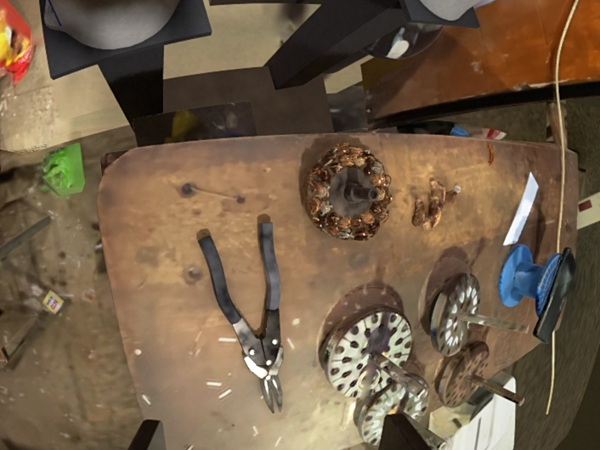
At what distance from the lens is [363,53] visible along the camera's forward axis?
45.55 inches

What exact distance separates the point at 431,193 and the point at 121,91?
0.631 m

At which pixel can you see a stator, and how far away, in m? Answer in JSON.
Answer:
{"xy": [350, 175], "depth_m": 0.419}

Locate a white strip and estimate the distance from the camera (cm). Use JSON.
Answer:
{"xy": [515, 225], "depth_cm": 62.0}

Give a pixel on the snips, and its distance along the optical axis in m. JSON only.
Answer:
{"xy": [271, 352], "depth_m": 0.417}

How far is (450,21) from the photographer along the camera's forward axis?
49.6 cm

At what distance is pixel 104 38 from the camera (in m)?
0.287

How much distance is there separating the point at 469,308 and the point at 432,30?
822 millimetres

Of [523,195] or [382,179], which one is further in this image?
[523,195]

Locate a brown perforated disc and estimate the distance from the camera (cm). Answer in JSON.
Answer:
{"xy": [471, 362], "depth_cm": 57.3}

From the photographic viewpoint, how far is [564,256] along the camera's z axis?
1.746 feet

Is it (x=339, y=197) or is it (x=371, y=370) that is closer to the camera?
(x=339, y=197)

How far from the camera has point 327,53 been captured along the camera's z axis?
81.4cm

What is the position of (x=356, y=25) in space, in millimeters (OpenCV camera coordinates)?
(134, -431, 643)

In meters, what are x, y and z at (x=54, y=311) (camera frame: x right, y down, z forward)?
(-1.281, 0.450, 1.409)

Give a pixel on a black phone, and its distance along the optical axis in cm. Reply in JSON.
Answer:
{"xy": [546, 313], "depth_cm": 51.9}

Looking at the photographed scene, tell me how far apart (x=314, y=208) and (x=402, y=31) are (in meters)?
0.781

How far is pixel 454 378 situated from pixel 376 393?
18.4 cm

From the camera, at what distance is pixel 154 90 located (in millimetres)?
696

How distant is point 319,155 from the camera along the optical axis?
1.350ft

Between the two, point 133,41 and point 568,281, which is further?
point 568,281

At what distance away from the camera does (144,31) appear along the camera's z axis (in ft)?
1.009

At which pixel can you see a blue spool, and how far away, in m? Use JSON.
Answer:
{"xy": [513, 271], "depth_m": 0.613}
